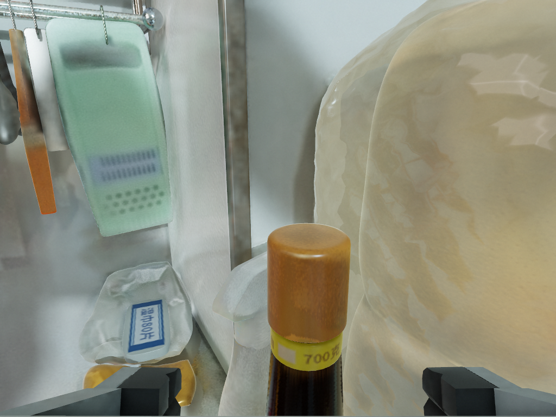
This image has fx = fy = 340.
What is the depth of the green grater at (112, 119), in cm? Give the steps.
Physical span ~ 25.9 cm
Endpoints: (91, 20), (137, 229)
Span in pixels = sqrt((137 - 91)**2 + (229 - 20)**2) = 214 px
Depth = focal length * physical span / span in pixels = 340 * 25.9 / 214 = 41.1 cm
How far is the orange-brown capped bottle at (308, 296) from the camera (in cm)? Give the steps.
Physical span ~ 4.6 cm
Endpoints: (308, 223), (308, 343)
Span in pixels = 343 - 223 = 120 px
Depth = focal length * physical span / span in pixels = 340 * 4.6 / 120 = 13.0 cm
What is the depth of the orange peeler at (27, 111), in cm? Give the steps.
Physical span ~ 20.0 cm
Endpoints: (11, 28), (48, 213)
Span in pixels = sqrt((48 - 11)**2 + (213 - 28)**2) = 189 px
Depth = focal length * physical span / span in pixels = 340 * 20.0 / 189 = 36.0 cm
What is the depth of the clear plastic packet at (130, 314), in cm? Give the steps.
Physical span ~ 14.0 cm
Endpoints: (89, 317), (191, 310)
Span in pixels = sqrt((191 - 89)**2 + (317 - 310)**2) = 102 px
Depth = focal length * physical span / span in pixels = 340 * 14.0 / 102 = 46.7 cm
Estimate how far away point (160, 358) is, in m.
0.420
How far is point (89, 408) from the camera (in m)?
0.066
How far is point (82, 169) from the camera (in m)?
0.413
